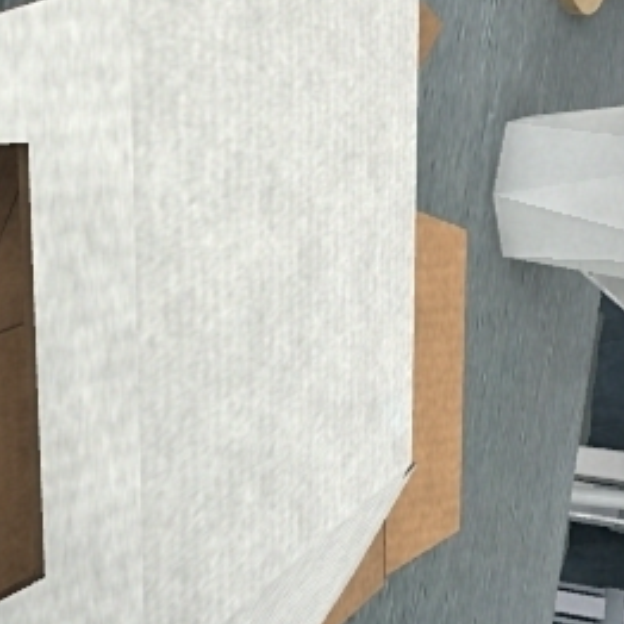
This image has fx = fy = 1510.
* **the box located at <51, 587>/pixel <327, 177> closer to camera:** The box located at <51, 587>.
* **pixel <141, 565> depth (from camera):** 26.9cm.
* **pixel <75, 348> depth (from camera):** 24.8cm.
